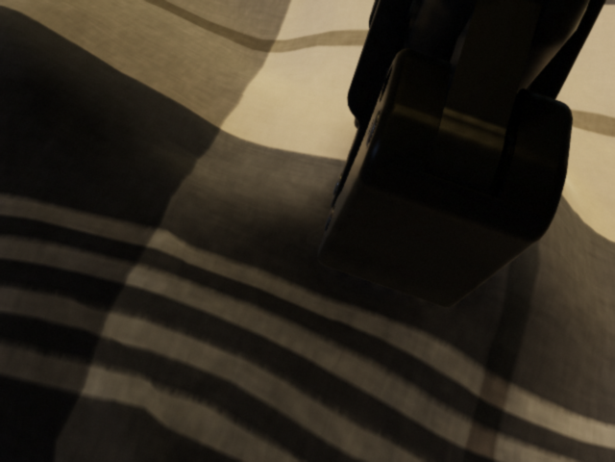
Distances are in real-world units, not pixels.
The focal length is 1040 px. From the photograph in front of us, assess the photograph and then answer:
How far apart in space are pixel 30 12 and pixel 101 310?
0.103 meters

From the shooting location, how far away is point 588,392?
209 mm

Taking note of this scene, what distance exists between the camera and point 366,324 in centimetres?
19.3

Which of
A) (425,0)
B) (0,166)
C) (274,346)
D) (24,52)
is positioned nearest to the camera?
(425,0)

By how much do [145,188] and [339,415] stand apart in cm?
6.1

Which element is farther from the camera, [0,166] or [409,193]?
[0,166]

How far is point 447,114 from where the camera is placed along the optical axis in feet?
0.460

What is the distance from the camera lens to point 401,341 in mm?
194

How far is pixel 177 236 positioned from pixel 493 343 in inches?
2.58

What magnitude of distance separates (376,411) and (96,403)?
50 mm

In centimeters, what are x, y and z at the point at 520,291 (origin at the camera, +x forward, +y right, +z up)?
(21.3, 4.4, -1.2)

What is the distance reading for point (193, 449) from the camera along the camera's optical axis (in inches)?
6.59

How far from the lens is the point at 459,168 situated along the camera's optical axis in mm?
138

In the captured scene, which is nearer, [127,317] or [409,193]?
[409,193]

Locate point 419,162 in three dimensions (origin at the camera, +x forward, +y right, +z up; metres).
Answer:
(0.138, 0.015, 0.009)

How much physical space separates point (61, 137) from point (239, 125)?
5.7cm

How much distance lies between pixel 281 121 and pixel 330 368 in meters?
0.094

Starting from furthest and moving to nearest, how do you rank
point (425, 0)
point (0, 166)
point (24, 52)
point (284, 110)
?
point (284, 110) > point (24, 52) > point (0, 166) > point (425, 0)

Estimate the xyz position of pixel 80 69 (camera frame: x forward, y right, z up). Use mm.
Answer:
(237, -52, 37)

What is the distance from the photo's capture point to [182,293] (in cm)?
18.3

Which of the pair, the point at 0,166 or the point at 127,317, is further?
the point at 0,166

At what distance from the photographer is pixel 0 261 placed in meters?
0.185

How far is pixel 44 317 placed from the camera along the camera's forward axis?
0.580 feet
